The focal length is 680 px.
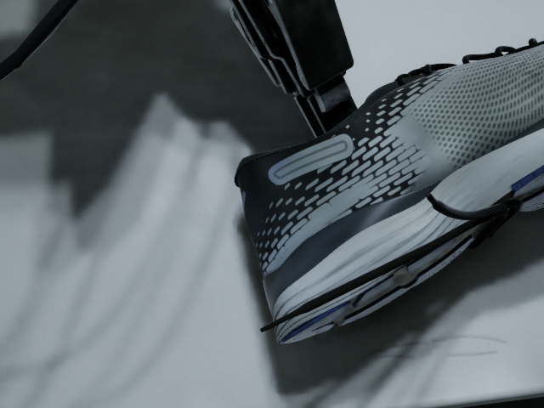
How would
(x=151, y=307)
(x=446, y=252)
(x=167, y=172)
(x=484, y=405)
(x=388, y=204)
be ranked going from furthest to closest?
(x=484, y=405) > (x=167, y=172) > (x=151, y=307) > (x=446, y=252) > (x=388, y=204)

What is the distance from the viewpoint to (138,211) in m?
0.442

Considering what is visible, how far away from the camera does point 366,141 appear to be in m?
0.345

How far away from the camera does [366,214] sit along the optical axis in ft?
1.088

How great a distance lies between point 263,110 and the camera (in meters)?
0.455

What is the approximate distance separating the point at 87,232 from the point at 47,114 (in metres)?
0.094

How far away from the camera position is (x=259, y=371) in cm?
40.0

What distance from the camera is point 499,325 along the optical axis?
1.289 ft

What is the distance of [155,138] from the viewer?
1.502 ft

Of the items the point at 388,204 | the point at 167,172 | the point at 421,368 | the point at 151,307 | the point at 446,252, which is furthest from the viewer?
the point at 167,172

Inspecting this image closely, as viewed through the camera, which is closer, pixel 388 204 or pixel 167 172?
pixel 388 204

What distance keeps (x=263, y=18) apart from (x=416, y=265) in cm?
14.9

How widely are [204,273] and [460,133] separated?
0.179 meters

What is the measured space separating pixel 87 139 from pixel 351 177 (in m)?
0.207

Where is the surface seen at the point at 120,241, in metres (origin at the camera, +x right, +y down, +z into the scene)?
(-0.097, 0.024, 0.436)

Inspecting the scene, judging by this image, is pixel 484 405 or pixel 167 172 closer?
pixel 167 172

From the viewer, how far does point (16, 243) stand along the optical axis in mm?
444

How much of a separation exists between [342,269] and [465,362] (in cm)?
11.6

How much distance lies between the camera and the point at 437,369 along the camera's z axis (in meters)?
0.389

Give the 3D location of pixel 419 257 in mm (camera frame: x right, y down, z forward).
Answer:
(68, 25, 318)

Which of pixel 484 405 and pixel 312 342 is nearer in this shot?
pixel 312 342

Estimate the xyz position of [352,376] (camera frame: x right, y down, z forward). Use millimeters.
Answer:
(46, 99, 393)
